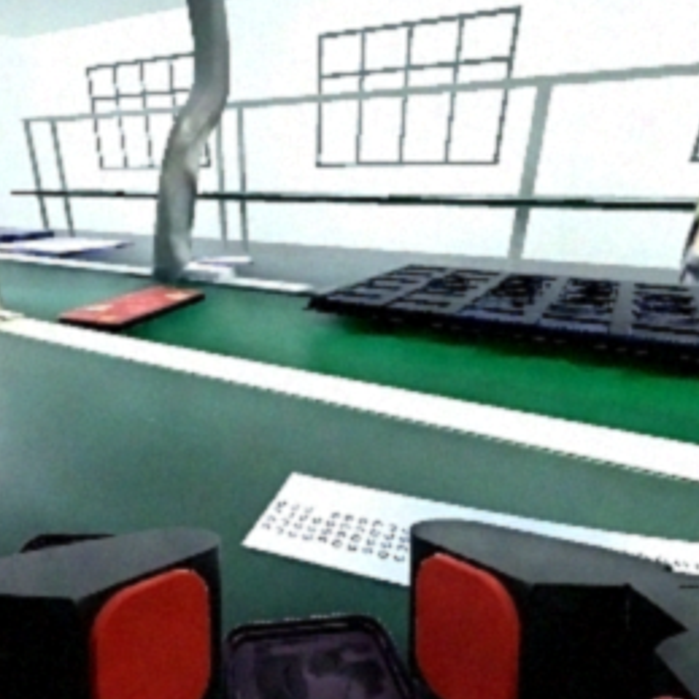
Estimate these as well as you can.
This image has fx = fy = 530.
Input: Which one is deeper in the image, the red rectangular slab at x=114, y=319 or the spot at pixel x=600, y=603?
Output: red rectangular slab at x=114, y=319
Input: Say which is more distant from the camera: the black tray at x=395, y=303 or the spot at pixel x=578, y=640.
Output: black tray at x=395, y=303
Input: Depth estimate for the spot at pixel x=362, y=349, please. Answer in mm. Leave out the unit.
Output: 494
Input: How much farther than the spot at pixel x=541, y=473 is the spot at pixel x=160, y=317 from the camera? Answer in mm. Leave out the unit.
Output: 306
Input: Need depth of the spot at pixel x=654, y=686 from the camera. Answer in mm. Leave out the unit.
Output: 74
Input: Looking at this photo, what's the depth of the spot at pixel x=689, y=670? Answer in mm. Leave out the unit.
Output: 69
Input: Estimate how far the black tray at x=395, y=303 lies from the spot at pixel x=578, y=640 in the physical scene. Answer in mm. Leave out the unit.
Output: 499
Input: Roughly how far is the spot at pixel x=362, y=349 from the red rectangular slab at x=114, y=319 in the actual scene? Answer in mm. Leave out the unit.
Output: 254
